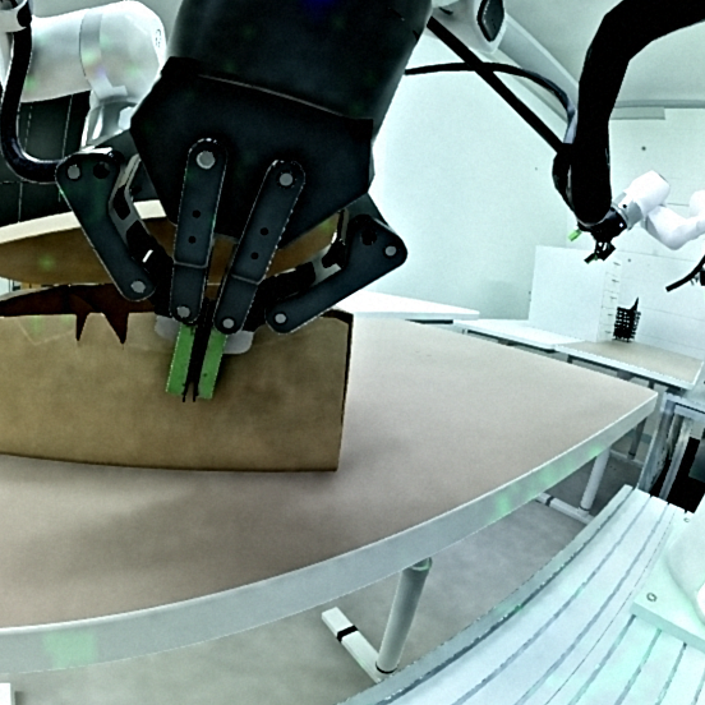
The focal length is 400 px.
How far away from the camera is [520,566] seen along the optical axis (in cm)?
128.6

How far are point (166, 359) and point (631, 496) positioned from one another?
0.58 metres

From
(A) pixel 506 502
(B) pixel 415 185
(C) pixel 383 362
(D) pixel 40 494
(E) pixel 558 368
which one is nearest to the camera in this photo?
(D) pixel 40 494

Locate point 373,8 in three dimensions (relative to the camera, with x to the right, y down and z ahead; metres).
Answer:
(0.008, -0.086, 0.075)

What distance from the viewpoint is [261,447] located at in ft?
0.64

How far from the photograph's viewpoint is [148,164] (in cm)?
10.7

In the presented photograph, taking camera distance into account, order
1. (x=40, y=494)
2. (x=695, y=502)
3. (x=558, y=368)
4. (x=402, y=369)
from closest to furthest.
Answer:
(x=40, y=494) → (x=402, y=369) → (x=558, y=368) → (x=695, y=502)

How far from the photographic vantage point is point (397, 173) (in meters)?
1.81

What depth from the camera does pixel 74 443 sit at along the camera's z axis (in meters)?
0.17

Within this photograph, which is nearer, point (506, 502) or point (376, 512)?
point (376, 512)

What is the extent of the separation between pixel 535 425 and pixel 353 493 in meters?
0.19

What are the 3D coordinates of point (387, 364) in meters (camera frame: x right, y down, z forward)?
(0.040, 0.014, 0.462)

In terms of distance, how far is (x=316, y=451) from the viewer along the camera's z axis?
0.20m

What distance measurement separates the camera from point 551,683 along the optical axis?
0.19 meters

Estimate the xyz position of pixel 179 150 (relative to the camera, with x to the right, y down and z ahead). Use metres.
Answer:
(-0.052, -0.064, 0.106)

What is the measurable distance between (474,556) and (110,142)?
63.04 inches

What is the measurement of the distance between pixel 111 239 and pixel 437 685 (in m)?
0.30

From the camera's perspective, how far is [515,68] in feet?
0.39

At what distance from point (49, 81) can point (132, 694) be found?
119.5cm

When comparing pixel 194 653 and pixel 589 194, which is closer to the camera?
pixel 589 194

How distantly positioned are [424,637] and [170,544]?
1157mm

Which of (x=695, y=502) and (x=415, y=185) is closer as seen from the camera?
(x=695, y=502)

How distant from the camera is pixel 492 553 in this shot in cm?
136.6
